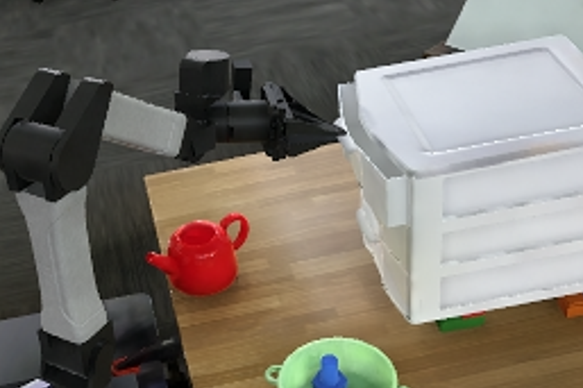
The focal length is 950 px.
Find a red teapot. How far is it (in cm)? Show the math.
Pixel: (196, 266)
Edges: (172, 284), (247, 220)
Size in the image = sqrt((247 - 172)^2 + (284 - 220)^2) = 99 px
Real size: about 15.7 cm
Distance = focal length * real size / size in the image = 950 * 15.7 / 99 = 150.7 cm
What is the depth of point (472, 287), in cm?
129.8
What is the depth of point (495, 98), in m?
1.27
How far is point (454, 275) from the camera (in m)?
1.28
